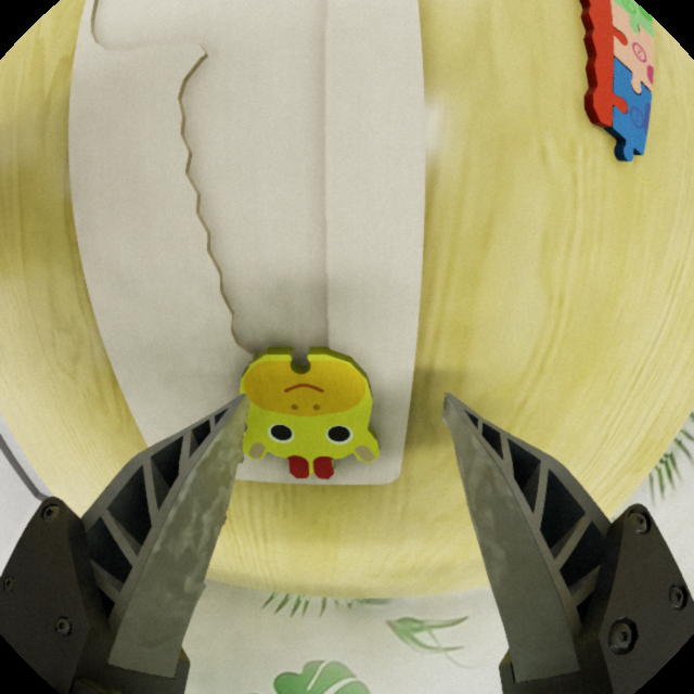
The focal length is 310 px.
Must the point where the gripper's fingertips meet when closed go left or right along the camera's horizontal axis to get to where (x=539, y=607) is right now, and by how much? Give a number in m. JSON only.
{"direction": "right", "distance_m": 0.033}

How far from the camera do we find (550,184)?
3.42 inches

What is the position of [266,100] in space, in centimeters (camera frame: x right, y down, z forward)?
(-2.5, -7.8, 7.4)

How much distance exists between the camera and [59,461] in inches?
6.71

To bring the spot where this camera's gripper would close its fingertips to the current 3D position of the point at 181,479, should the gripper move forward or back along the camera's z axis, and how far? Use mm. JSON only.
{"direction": "back", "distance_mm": 45}

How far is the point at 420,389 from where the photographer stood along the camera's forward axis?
0.129 meters

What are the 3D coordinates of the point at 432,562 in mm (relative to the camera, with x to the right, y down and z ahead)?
(75, 190, 221)

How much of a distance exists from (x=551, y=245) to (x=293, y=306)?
4.02 inches

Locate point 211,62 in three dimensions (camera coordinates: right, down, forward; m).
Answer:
(-0.045, -0.094, 0.065)

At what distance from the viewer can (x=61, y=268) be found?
0.323 feet

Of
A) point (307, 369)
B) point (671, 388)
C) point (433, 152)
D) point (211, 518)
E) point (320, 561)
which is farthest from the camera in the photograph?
point (320, 561)

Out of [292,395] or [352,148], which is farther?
[292,395]

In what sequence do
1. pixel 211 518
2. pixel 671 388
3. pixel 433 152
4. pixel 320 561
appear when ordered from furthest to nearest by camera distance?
pixel 320 561, pixel 671 388, pixel 433 152, pixel 211 518

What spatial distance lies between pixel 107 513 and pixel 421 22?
0.524ft

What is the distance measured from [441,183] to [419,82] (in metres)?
0.035

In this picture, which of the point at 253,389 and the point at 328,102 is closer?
the point at 328,102

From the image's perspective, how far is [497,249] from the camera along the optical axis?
0.100 metres

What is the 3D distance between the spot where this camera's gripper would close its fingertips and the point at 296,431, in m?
0.039

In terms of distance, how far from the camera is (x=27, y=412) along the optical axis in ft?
0.477

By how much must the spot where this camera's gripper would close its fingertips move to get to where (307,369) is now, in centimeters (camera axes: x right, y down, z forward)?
(-1.5, -1.3, 1.8)

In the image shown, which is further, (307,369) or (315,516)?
(315,516)

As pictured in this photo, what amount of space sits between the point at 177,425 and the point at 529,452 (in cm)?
14.5

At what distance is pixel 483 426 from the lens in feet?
0.246

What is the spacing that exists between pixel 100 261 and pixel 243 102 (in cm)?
8.2

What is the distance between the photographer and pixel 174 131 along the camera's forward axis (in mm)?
74

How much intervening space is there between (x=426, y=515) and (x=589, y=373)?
0.132m

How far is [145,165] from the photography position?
7.8 cm
